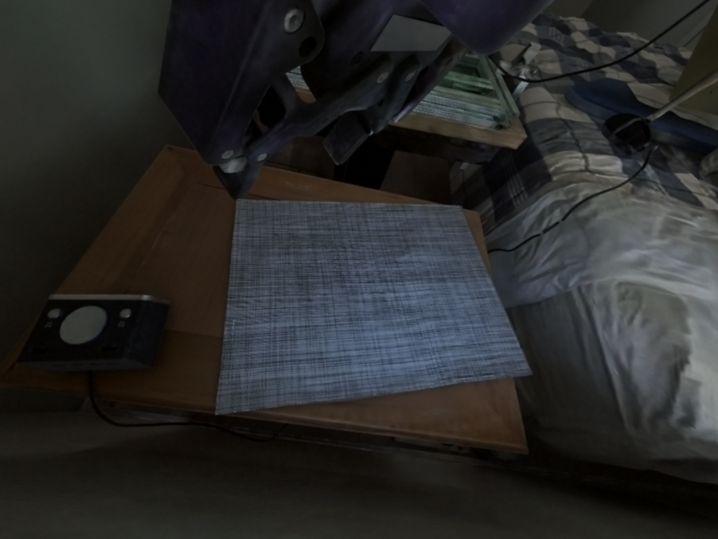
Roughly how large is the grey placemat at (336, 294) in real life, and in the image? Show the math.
Physical size ≈ 44.4 cm
Edges: (226, 307), (491, 278)
Size in the image = √((491 - 226)² + (307 - 278)²) = 267 px
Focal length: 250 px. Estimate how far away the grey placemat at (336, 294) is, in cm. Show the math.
Depth = focal length · physical size / size in the image = 250 · 44.4 / 267 = 41.6 cm
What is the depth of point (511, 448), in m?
0.327
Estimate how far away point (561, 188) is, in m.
0.610
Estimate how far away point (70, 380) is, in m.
0.283
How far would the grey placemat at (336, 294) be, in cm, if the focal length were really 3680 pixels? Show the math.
Depth = focal length · physical size / size in the image = 3680 · 44.4 / 267 = 612.0 cm
